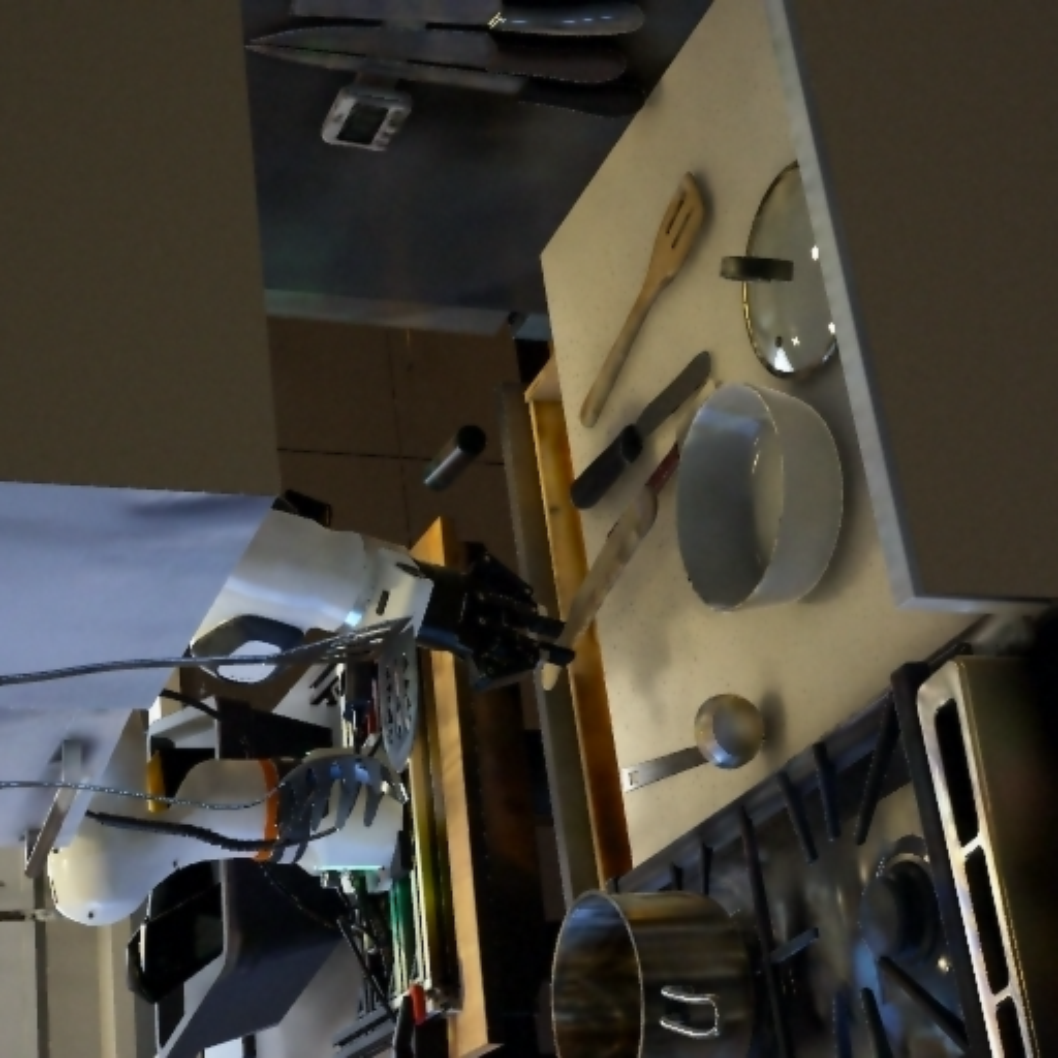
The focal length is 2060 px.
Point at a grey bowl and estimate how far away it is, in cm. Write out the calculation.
Pixel: (734, 478)
Edge pixels: (759, 386), (759, 609)
Span in pixels = 609 − 386 = 223 px
True span ≈ 16.7 cm
Distance = focal length × true span ÷ span in pixels = 2060 × 16.7 ÷ 223 = 154.3 cm
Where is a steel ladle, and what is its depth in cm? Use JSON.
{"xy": [730, 722], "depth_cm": 160.4}
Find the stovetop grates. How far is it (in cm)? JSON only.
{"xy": [773, 794], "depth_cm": 152.7}
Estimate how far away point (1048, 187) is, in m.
1.46
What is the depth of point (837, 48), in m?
1.44
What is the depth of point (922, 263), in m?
1.38
